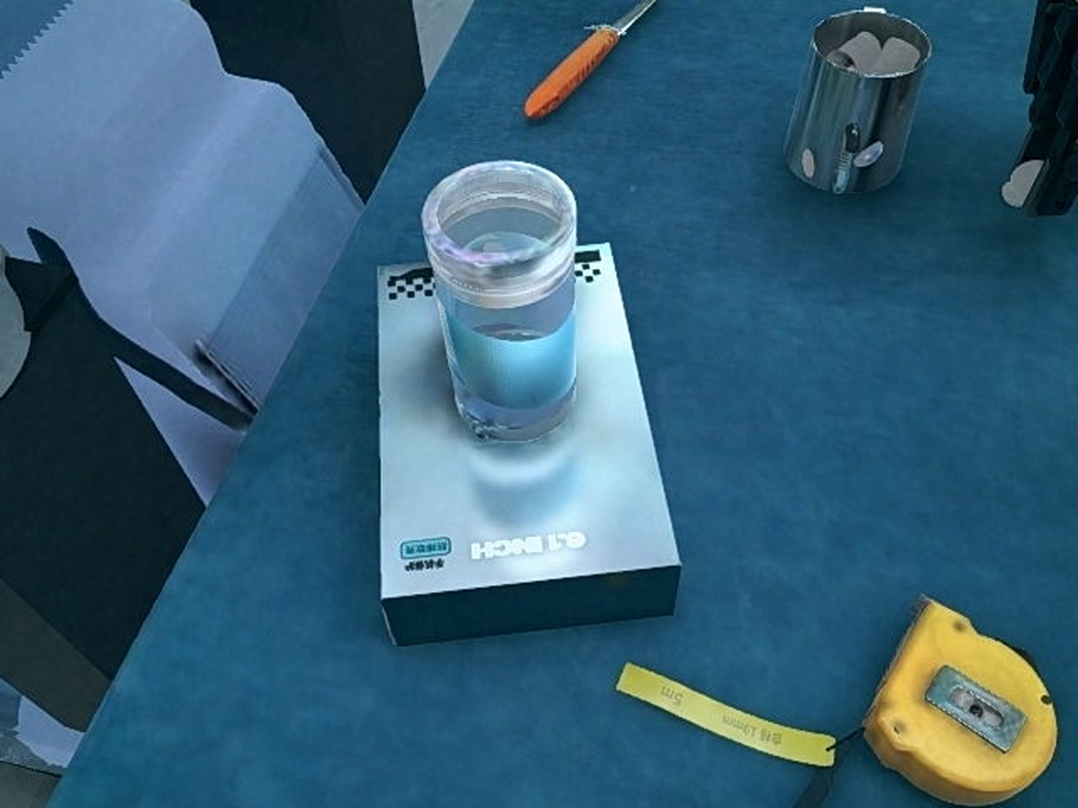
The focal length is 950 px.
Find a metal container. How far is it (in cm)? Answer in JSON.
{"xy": [821, 108], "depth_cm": 53.8}
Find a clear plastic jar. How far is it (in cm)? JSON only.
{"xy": [509, 347], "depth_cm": 36.0}
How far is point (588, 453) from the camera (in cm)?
41.0
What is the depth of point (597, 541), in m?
0.38
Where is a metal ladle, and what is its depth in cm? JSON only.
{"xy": [558, 76], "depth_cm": 63.1}
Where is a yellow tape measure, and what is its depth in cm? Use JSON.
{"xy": [940, 717], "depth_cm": 35.4}
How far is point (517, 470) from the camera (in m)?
0.41
